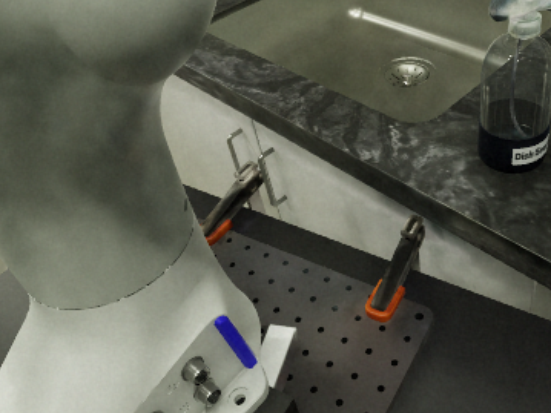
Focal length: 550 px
**Compute the norm of the vector from the clear soap bottle at (524, 77) to the point at (432, 186).**
15.8 centimetres

**Give me the direct distance from the point at (315, 398) to the point at (315, 62).**
78.1 centimetres

**Which of the two, the point at (432, 186) or the clear soap bottle at (524, 77), is further from the camera?**
the point at (432, 186)

**Which is nearer in depth, the point at (149, 77) or the point at (315, 398)?**
the point at (149, 77)

**Distance of the point at (108, 40) from the lens?**
20.2 centimetres

